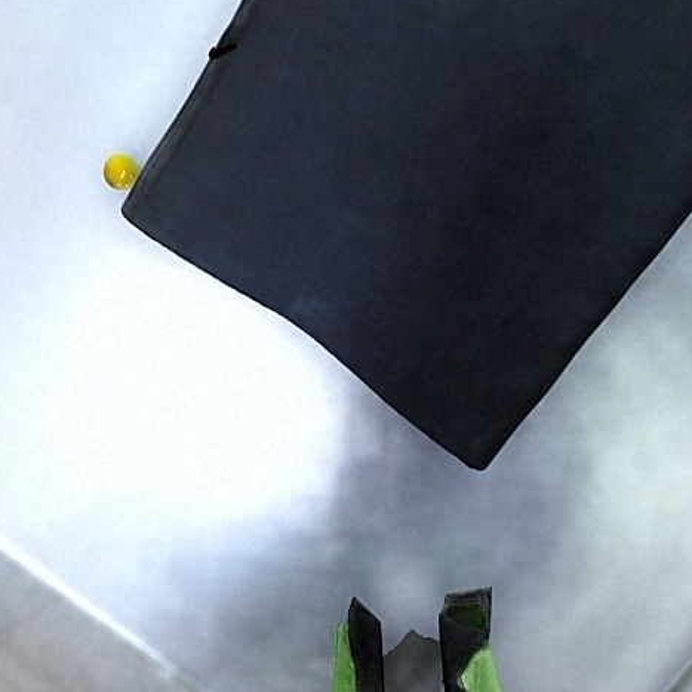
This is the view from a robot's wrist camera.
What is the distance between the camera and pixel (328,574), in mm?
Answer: 172
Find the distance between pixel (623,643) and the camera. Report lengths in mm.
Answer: 172
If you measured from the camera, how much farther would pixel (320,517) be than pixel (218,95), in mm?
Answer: 31
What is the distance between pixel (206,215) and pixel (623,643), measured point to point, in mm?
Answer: 117
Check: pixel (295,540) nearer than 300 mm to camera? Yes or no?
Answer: yes
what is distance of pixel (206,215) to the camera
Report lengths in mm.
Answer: 143
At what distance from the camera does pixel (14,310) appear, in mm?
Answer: 165
